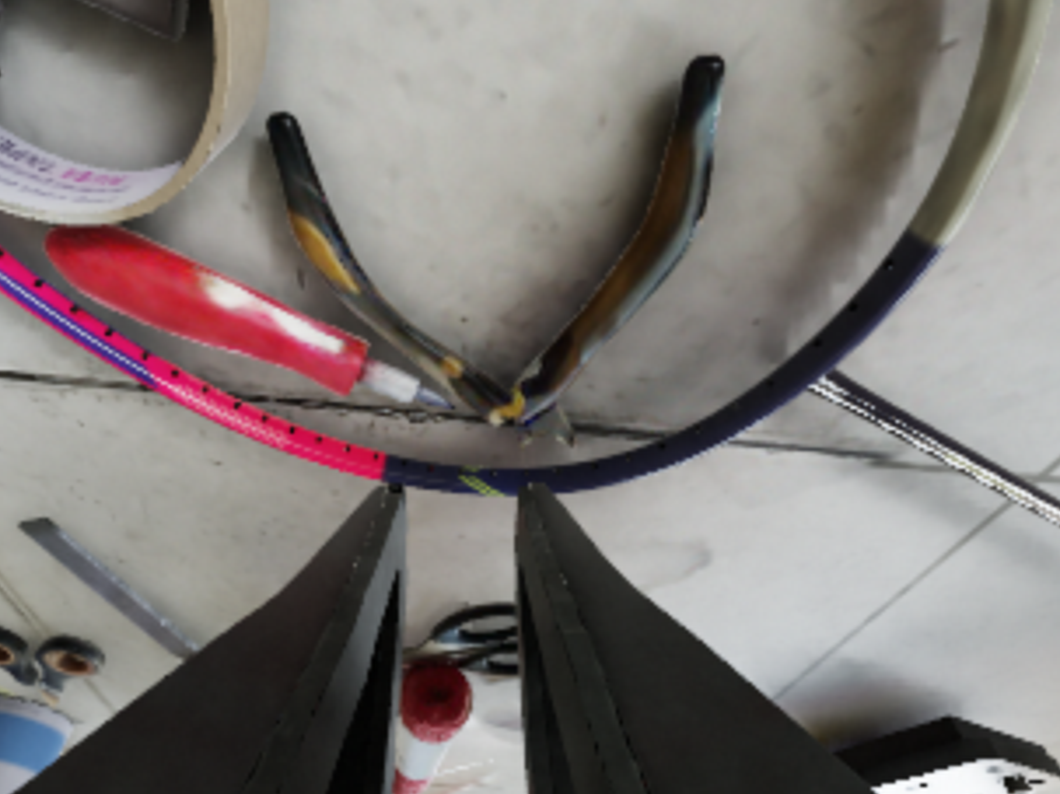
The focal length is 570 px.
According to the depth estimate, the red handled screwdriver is thirteen centimetres from the camera.
